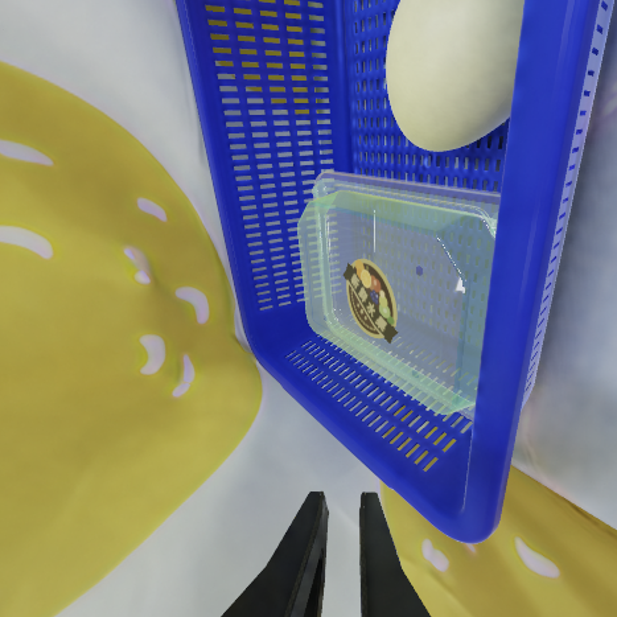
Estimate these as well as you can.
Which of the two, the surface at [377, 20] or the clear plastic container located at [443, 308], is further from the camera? the surface at [377, 20]
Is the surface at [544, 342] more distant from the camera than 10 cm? yes
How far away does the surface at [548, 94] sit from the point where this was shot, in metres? ~0.088 m
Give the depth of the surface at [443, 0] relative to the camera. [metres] ~0.140 m
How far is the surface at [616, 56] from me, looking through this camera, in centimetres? ~15.1 cm
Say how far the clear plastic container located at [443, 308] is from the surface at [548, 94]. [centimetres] ~10.7 cm
